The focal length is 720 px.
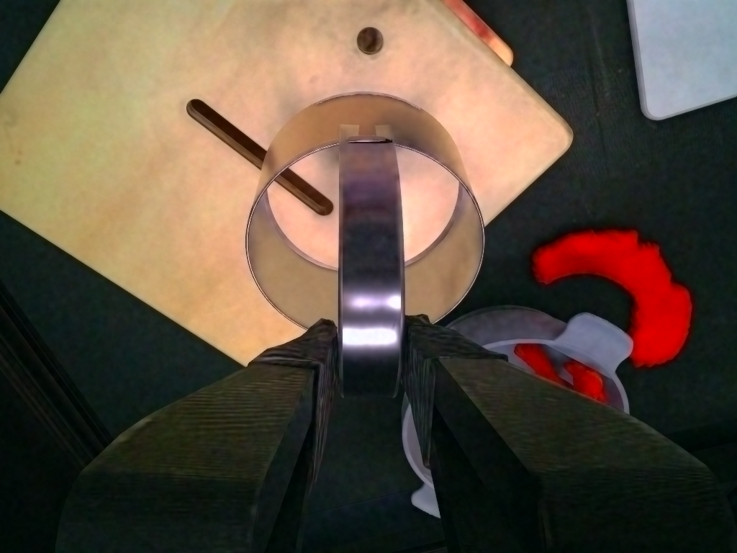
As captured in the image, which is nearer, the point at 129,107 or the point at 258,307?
the point at 129,107

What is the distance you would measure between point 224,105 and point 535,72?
168 millimetres

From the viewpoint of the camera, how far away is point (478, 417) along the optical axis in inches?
3.73

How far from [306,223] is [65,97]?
0.285 feet

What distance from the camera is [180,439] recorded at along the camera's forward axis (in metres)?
0.085

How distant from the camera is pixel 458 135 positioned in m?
0.235

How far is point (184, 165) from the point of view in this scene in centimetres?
24.0

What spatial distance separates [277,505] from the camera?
8.6 centimetres

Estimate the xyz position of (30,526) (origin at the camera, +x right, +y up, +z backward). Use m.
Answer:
(-0.186, -0.137, -0.394)

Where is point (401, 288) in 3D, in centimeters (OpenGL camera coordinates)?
(0.6, -0.2, -13.0)

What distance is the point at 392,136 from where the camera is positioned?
0.517 ft

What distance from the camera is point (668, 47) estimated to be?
325mm

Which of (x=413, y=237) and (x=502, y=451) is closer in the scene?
(x=502, y=451)

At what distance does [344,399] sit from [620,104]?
0.227m

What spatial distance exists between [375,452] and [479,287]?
0.449ft

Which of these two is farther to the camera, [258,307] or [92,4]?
[258,307]

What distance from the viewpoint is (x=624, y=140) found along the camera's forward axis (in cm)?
35.3
